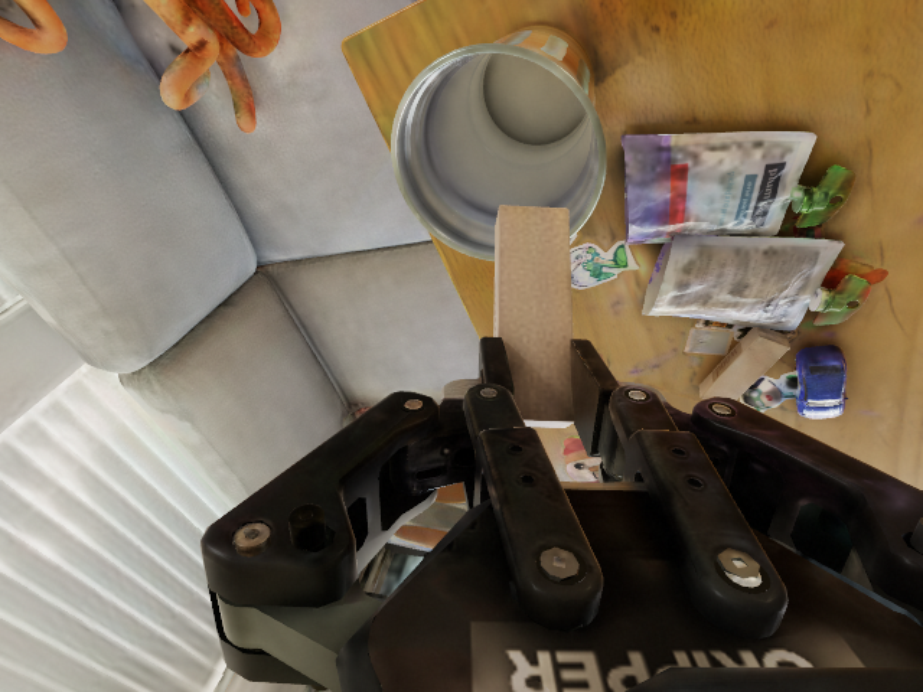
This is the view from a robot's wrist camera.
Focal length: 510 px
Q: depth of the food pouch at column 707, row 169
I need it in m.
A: The depth is 0.300 metres.
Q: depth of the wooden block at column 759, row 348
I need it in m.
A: The depth is 0.379 metres.
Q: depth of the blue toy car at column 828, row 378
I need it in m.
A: The depth is 0.369 metres.
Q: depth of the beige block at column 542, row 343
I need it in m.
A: The depth is 0.164 metres.
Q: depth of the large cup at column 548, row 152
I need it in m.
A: The depth is 0.325 metres.
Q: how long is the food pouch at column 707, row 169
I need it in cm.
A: Approximately 10.3 centimetres.
